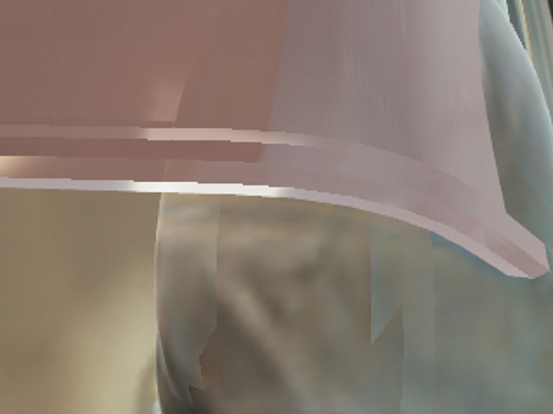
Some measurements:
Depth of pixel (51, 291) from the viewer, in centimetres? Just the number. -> 15.3
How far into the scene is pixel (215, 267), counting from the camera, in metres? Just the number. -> 0.064
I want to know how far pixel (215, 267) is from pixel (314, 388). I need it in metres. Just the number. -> 0.020
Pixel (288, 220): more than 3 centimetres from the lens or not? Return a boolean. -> true
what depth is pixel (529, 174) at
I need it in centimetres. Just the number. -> 6.6
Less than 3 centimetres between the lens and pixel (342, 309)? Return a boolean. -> false
